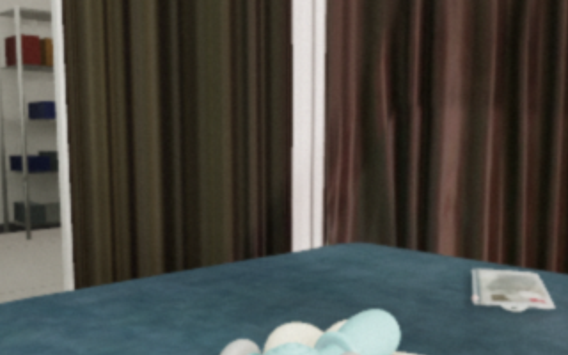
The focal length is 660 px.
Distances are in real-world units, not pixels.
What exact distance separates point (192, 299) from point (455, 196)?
490 mm

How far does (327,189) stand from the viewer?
3.943ft

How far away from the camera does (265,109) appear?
4.016 ft

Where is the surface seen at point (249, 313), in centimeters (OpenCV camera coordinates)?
(-3.6, 14.0, 68.0)

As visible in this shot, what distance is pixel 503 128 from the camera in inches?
39.06

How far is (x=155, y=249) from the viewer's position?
51.76 inches

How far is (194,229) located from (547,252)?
65.1 cm

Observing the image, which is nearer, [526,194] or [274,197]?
[526,194]

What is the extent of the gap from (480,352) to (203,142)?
81.6cm

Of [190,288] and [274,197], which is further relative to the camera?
[274,197]

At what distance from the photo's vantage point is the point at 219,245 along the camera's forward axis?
1.271 meters

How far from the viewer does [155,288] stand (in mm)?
796

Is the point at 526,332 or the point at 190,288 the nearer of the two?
the point at 526,332

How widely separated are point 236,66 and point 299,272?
50.0 centimetres

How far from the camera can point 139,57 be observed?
129.5 centimetres

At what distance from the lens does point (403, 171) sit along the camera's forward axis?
1090mm

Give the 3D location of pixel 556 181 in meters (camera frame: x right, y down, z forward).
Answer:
(0.407, 0.006, 0.964)
